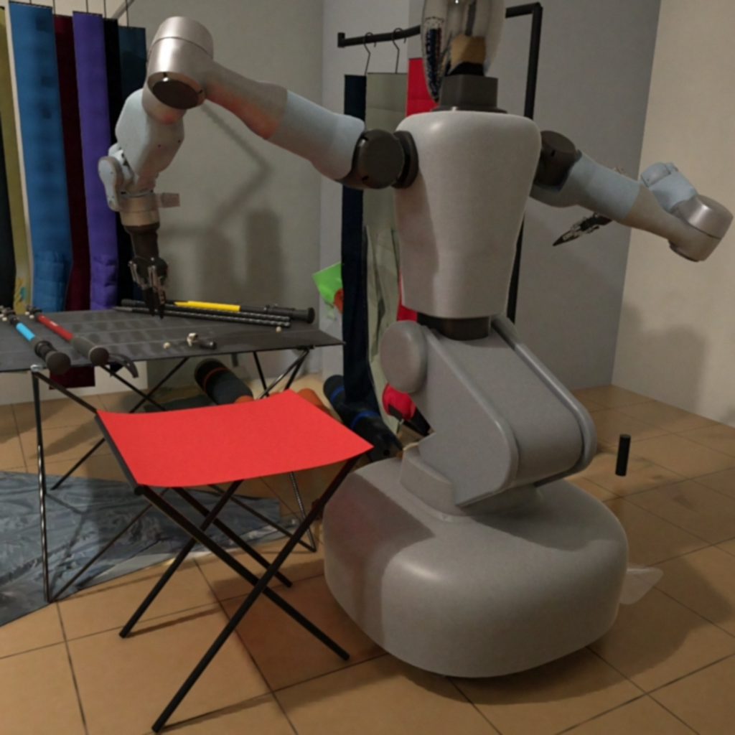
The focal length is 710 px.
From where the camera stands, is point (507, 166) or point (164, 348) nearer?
point (507, 166)

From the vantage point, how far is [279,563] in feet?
3.897

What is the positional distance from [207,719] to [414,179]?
0.996m

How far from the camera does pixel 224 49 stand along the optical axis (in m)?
2.676

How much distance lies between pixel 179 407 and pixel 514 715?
1689 millimetres

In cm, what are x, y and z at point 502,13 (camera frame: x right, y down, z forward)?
(24.1, -63.0, 126.9)

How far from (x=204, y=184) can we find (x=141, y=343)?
1374 mm

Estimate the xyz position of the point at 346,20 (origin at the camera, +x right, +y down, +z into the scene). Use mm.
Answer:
(-79, -1288, 2640)

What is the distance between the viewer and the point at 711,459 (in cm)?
239.7

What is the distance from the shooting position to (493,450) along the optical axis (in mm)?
1212

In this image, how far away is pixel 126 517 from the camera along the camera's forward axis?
1.821 meters

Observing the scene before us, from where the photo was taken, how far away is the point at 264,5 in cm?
269.4

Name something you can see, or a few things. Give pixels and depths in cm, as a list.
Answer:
- red folding stool (215, 444): 123.0 cm
- blue trekking pole (57, 364): 133.2 cm
- red trekking pole (100, 357): 139.2 cm

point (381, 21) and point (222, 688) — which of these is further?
point (381, 21)

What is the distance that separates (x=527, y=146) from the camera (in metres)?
1.293

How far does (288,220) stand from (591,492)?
1.626 metres

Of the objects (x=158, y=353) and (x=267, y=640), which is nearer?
(x=267, y=640)

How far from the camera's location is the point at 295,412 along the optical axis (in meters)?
1.378
